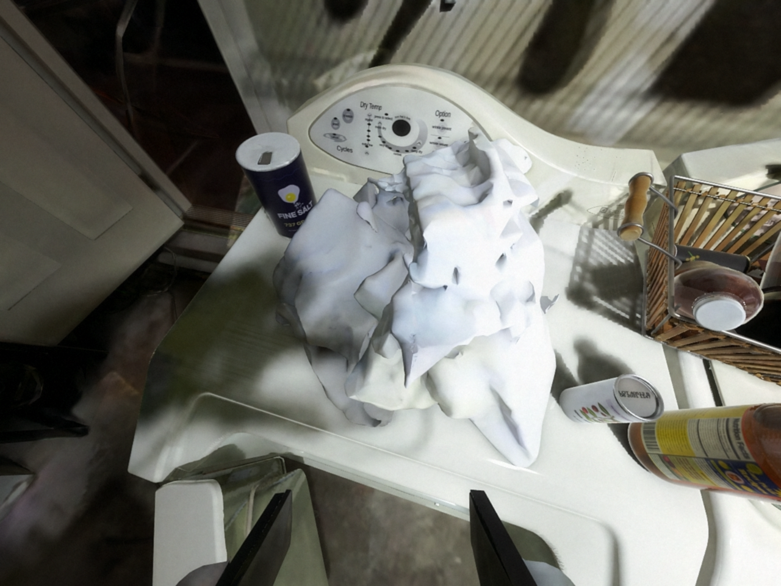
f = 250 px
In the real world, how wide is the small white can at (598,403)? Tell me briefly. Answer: Somewhere near 4.6 cm.
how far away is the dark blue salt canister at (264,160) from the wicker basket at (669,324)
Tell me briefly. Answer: Roughly 59.7 cm.
